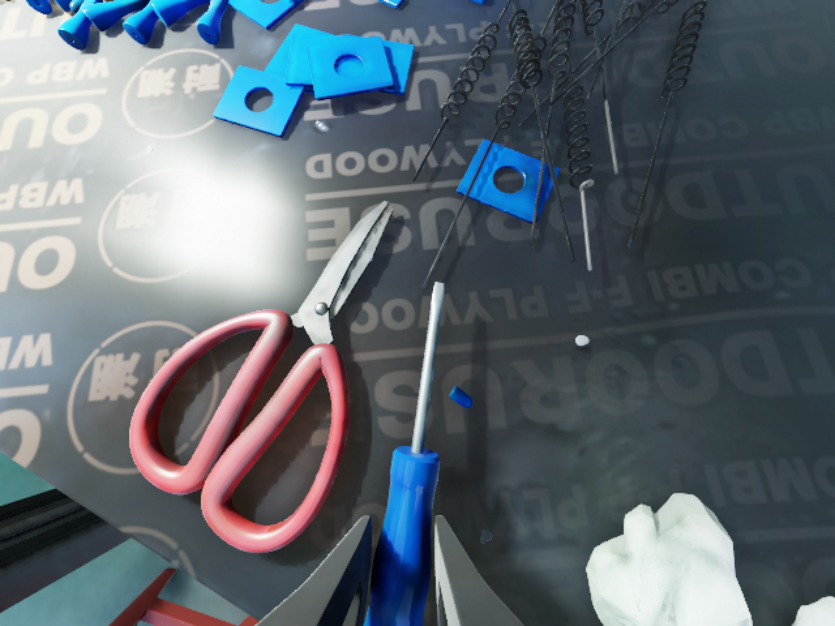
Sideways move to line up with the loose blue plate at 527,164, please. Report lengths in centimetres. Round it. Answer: right: 6cm
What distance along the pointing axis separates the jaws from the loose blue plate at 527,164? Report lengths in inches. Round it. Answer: 2in
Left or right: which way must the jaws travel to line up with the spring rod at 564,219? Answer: right
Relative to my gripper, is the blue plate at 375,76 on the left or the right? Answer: left
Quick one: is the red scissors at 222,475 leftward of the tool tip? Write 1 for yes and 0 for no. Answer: 1
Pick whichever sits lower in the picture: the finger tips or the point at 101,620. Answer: the point at 101,620
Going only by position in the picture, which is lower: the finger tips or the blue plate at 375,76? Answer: the finger tips
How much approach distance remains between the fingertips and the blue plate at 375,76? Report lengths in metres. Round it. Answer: 0.06m
